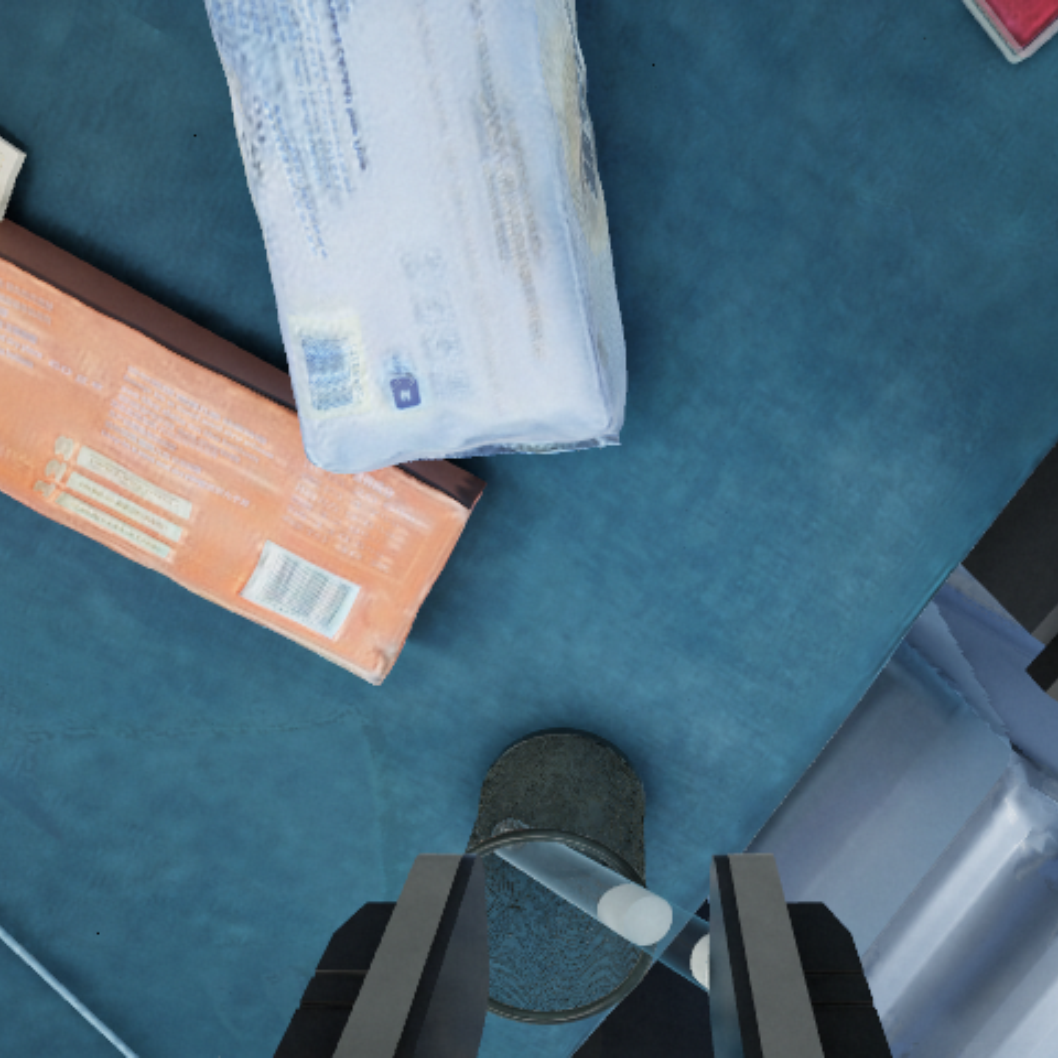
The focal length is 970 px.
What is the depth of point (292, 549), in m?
0.388
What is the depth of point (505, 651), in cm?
45.7
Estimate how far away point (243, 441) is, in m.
0.376
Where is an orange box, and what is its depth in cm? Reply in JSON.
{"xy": [168, 437], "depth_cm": 37.4}
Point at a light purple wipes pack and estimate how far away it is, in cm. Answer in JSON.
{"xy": [483, 175], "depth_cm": 29.7}
